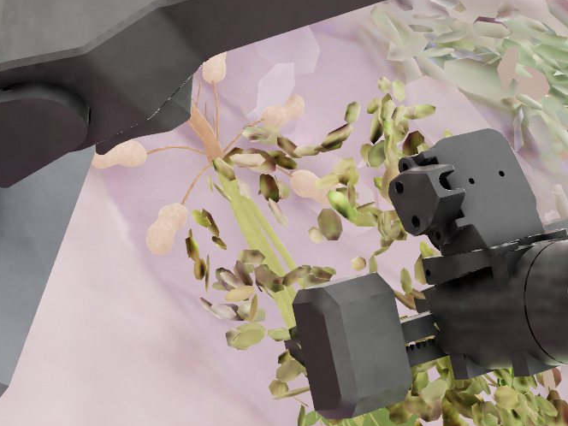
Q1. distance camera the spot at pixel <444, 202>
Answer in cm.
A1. 89.9 centimeters.

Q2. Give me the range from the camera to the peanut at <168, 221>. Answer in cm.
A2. 102.9 centimeters.

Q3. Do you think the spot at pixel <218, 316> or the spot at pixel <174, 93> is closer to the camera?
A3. The spot at pixel <174, 93>.

